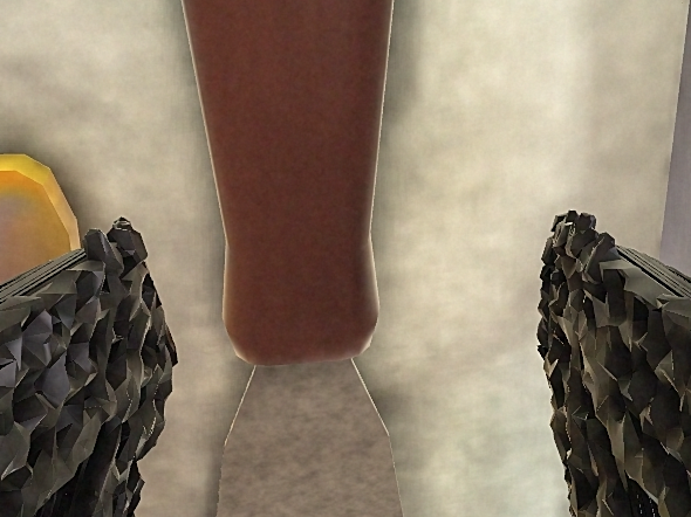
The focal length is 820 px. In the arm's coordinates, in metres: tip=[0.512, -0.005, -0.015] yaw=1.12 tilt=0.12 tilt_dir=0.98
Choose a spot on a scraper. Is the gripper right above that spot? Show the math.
Scraper: pixel (299, 74)
Where the gripper would land: (339, 176)
Offset right in the picture ≈ -0.005 m
Offset up in the picture ≈ 0.014 m
Picture right, in the arm's axes = (cos(yaw), sin(yaw)) = (cos(1.12), sin(1.12)) = (0.436, 0.900)
Picture up, in the arm's axes = (-sin(yaw), cos(yaw)) = (-0.900, 0.436)
Move = offset right × picture right + offset up × picture up = -0.005 × (0.436, 0.900) + 0.014 × (-0.900, 0.436) = (-0.015, 0.002) m
Target = tip + move = (0.512, -0.005) + (-0.015, 0.002) = (0.497, -0.003) m
Distance to move = √((-0.015)² + 0.002²) = 0.015 m
Lined up (within 0.02 m)? 0.015 < 0.02, so yes
